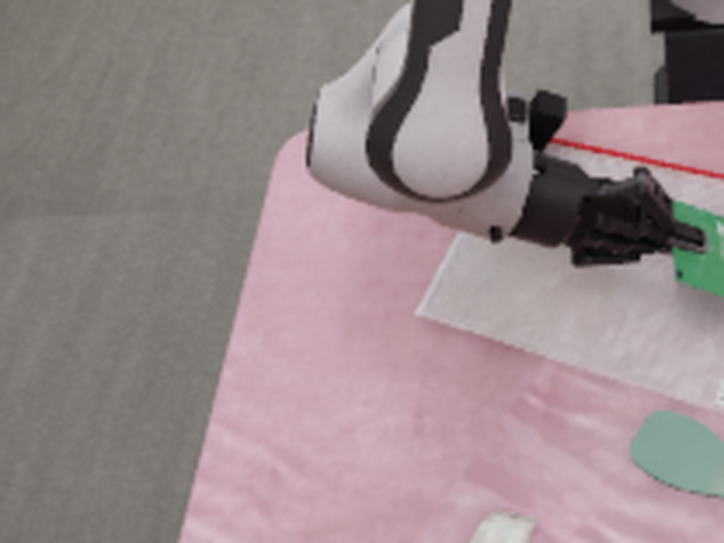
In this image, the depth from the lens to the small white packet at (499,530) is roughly 82.0 cm.
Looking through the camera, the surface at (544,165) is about 79.6 cm away.
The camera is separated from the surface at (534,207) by 78.9 cm.
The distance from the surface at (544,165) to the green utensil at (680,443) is 25.4 cm.
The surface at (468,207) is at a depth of 78.1 cm.
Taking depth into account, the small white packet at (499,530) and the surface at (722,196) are 38.3 cm apart.
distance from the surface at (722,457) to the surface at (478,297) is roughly 26.1 cm
